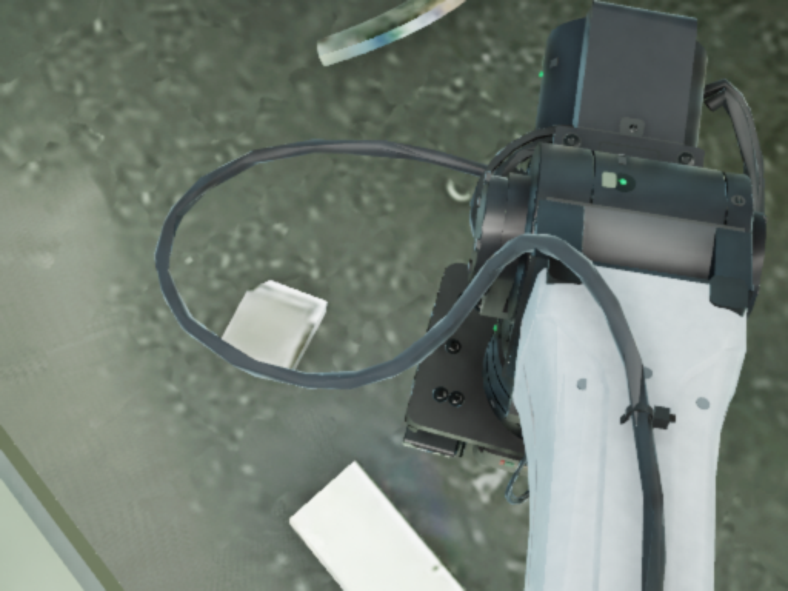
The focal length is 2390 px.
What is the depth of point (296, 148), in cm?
90.4
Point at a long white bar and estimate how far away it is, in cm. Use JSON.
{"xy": [365, 544], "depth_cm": 100.5}
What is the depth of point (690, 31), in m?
0.80
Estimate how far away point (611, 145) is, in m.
0.78
